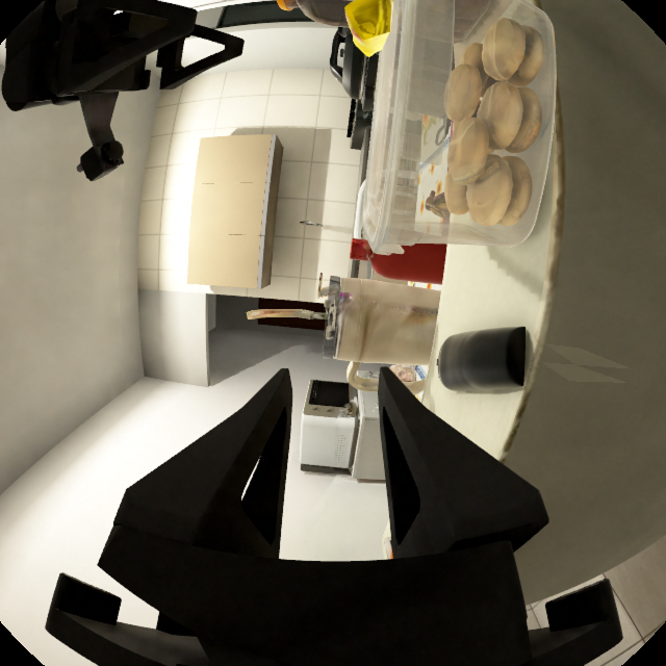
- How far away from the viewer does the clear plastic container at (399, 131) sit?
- About 9.9 cm.
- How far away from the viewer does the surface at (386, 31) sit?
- About 10.6 cm.
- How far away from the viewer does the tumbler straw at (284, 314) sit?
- About 37.5 cm.
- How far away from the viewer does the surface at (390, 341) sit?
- About 33.6 cm.
